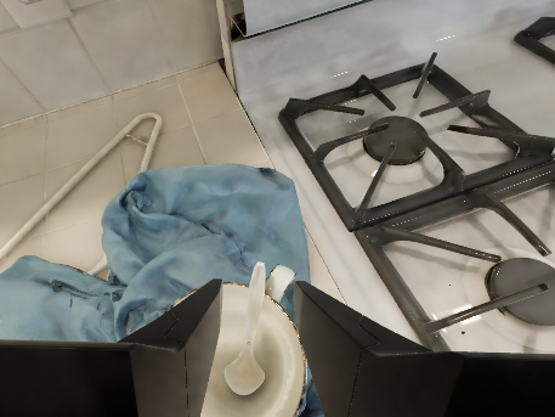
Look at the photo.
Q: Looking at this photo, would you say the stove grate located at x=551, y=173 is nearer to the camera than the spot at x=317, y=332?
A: no
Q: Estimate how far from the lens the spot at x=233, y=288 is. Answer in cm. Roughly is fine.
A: 16
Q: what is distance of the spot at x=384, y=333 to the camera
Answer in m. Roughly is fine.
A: 0.07
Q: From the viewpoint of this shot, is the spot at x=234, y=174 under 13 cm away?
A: no
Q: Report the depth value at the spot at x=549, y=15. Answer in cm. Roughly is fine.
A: 56
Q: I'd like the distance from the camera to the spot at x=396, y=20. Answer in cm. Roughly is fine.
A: 46
